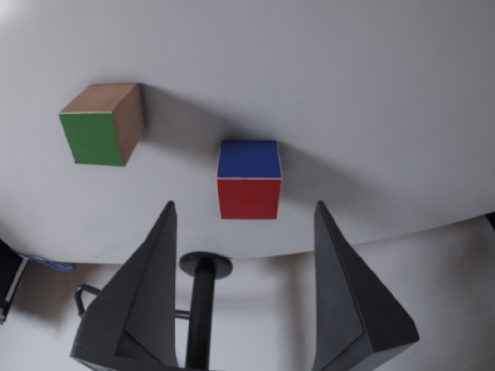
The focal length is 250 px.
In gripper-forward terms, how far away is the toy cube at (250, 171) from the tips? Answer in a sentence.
Projected onto the approach axis, the distance from the fingertips to the toy cube at (250, 171) comes to 3.3 cm.
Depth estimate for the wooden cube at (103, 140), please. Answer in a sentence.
Along the camera's viewing axis, the wooden cube at (103, 140) is 12.9 cm out.
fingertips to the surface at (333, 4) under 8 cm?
no
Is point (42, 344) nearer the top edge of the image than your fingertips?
No.
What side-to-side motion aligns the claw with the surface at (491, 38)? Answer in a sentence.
Seen from the wrist camera, the surface at (491, 38) is offset from the fingertips by 18.5 cm right.
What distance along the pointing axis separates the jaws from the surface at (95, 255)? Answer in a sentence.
Ignoring sideways offset, the surface at (95, 255) is ahead of the fingertips along the approach axis by 9.5 cm.
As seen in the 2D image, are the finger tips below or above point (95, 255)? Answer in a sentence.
The finger tips appear above point (95, 255) in the 2D image.
